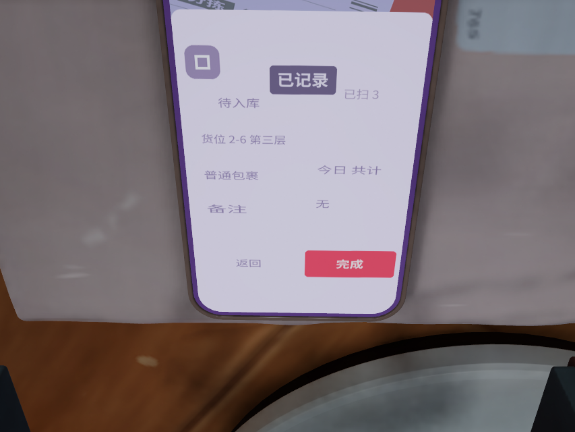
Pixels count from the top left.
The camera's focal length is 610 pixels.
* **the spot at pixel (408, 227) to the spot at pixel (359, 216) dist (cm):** 1.7
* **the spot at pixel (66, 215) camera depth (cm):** 21.6
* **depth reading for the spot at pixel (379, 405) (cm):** 31.0
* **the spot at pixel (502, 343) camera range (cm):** 31.8
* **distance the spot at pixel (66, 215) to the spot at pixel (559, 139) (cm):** 16.8
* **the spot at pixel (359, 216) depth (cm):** 20.0
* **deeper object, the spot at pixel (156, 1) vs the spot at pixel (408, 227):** spot at pixel (408, 227)
